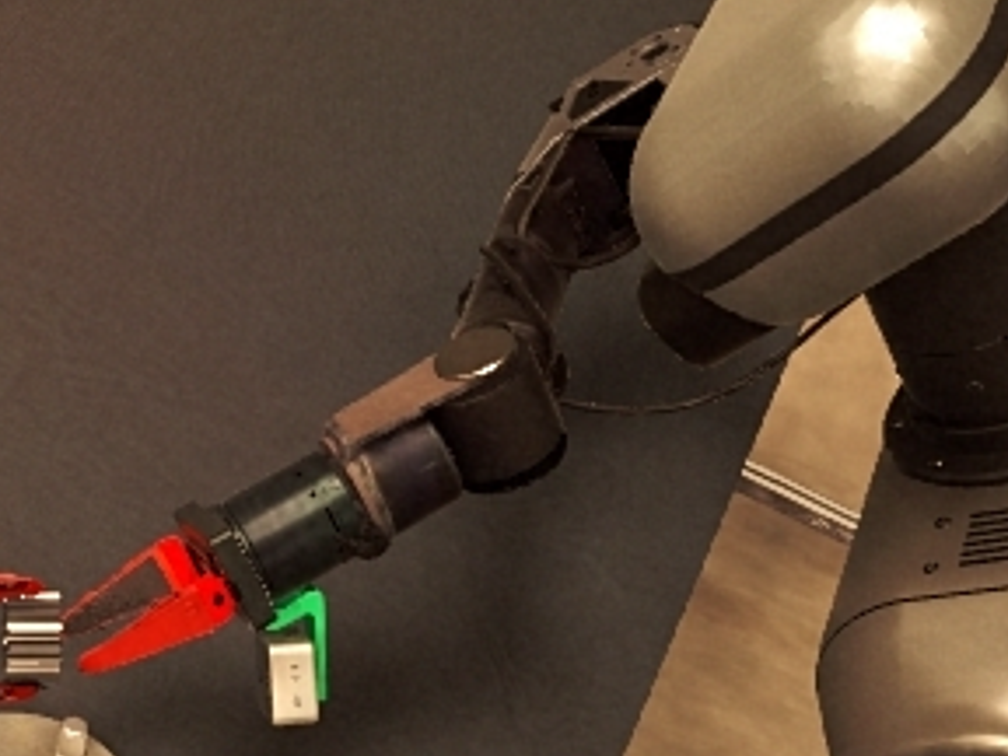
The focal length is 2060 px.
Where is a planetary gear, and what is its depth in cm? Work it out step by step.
Pixel: (29, 617)
Endpoints: (31, 595), (31, 681)
Span in pixels = 681 - 595 = 86 px
Physical span ≈ 4.1 cm
Distance from the camera = focal length × physical span / span in pixels = 2060 × 4.1 / 86 = 98.2 cm
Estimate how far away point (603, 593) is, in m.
1.280
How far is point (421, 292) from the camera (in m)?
1.433
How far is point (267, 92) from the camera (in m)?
1.549
